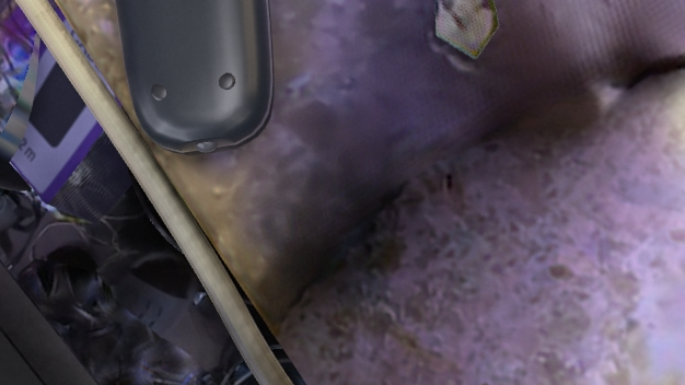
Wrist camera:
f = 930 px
- Looking at the image, how far left or right of the fingertips is the pale pointed scrap at (457, 3) (meters)?
- The left/right gap between the gripper fingers and the pale pointed scrap at (457, 3) measures 0.026 m right.
- In which direction and by how much should the end effector translate sideways to align with the spot at (213, 156) (meters)?
- I need to move sideways to line up with the spot at (213, 156), and the move is 0.032 m left.
- How far forward, along the gripper's axis, is the pale pointed scrap at (457, 3) from the tips of the jaws (meters)?
- Measured along the approach axis, the fingertips are short of the pale pointed scrap at (457, 3) by 0.126 m.
- How far left/right must the TCP travel to sit in line with the spot at (274, 307) (meters)?
- The TCP must translate sideways to align with the spot at (274, 307), by 0.017 m left.
- Project the fingertip-to-spot at (274, 307) vector onto the approach axis: how long is it (meters)?
- The approach depth from the fingertips to the spot at (274, 307) is about 0.094 m.
- In the picture from the camera on the wrist, what's the up/down difference between the pale pointed scrap at (457, 3) and the gripper's direction line (meters)?
- The end-effector-frame vertical offset from the gripper line to the pale pointed scrap at (457, 3) comes out to 0.002 m up.
